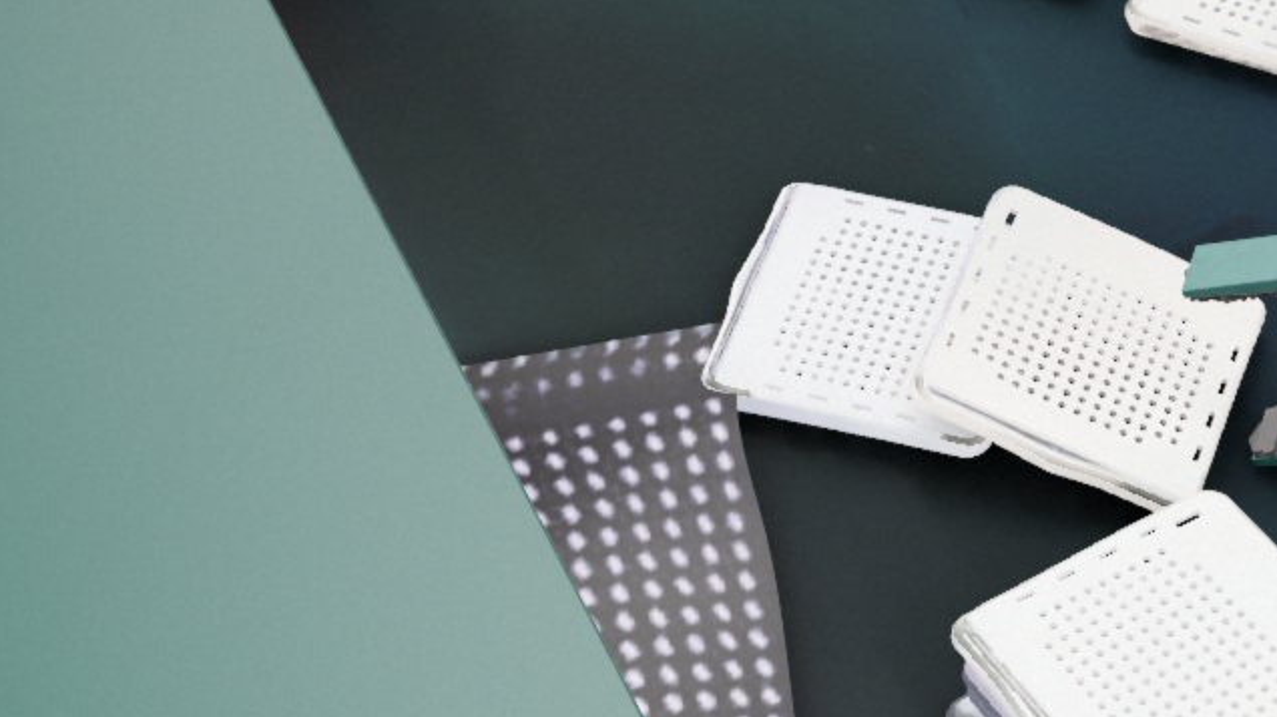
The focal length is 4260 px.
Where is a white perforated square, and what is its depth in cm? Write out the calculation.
Location: (1161, 274)
Edges: (950, 292), (1228, 414)
Span in the image = √((1228 - 950)² + (414 - 292)²) = 304 px
True span ≈ 11.7 cm
Depth = focal length · true span / span in the image = 4260 · 11.7 / 304 = 164.0 cm
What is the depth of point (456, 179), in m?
1.755
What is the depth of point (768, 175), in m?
1.748
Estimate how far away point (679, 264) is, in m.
1.721
